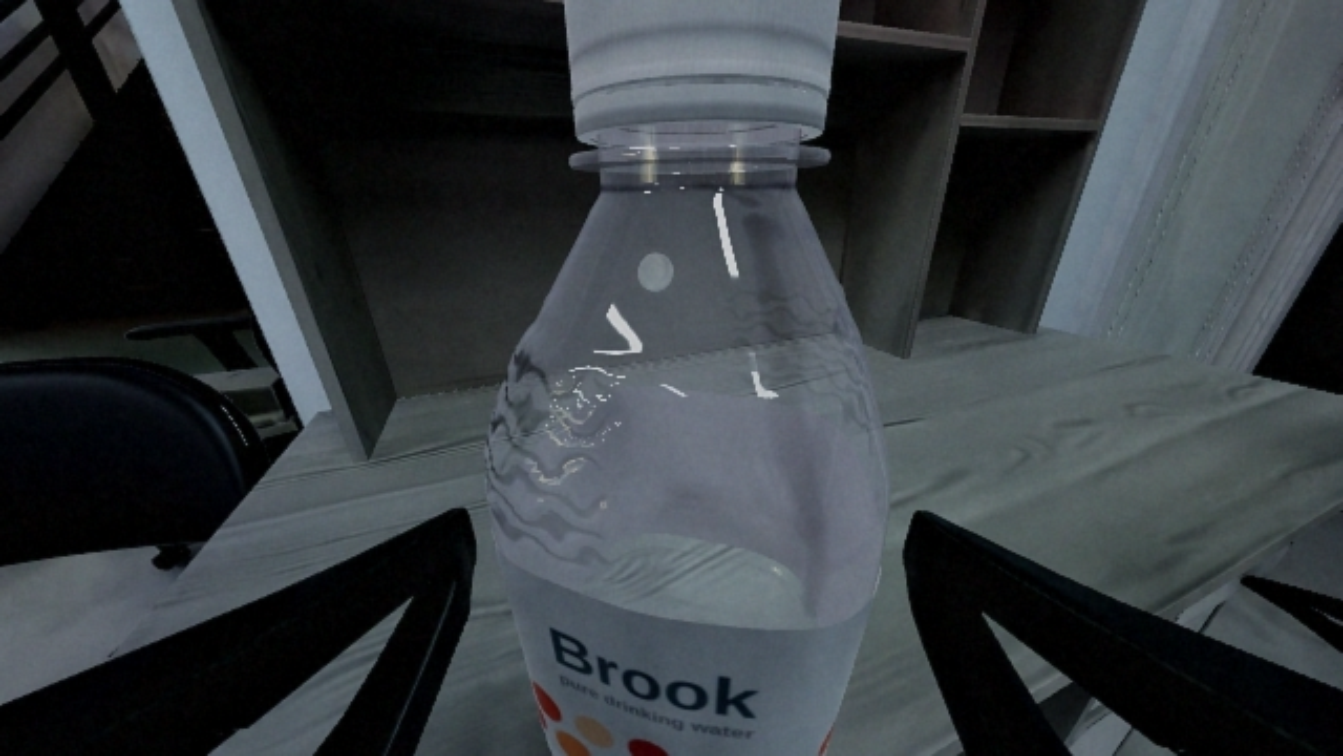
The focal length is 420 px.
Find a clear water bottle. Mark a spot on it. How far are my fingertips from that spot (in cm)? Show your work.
Where the fingertips would meet: pixel (685, 538), depth: about 9.2 cm
Clear water bottle: pixel (643, 574), depth: about 4.8 cm
Ahead = object depth - fingertip depth = 4.8 - 9.2 = -4.4 cm
Right of the fingertips: about -0.6 cm
Down from the fingertips: about -1.2 cm
Distance = sqrt(ahead^2 + right^2 + down^2) = sqrt((-4.4)^2 + (-0.6)^2 + (-1.2)^2) = 4.6 cm
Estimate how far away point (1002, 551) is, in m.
0.07
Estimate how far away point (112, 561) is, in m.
1.19
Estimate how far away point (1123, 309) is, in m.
1.05
